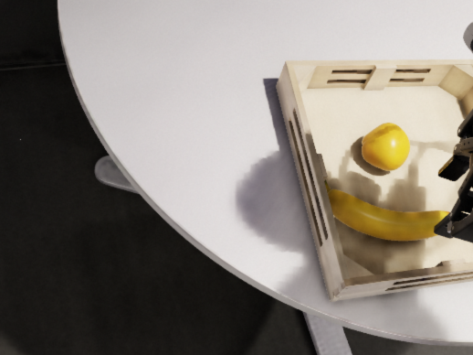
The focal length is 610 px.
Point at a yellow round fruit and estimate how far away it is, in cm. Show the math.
Pixel: (390, 141)
Edge pixels: (370, 163), (403, 130)
Apparent span = √((403 − 370)² + (163 − 130)²) = 47 px
Real span ≈ 5.7 cm
Distance = focal length × real span ÷ apparent span = 610 × 5.7 ÷ 47 = 74.0 cm
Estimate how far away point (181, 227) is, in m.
0.685
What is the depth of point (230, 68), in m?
0.802
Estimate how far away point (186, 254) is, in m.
1.475
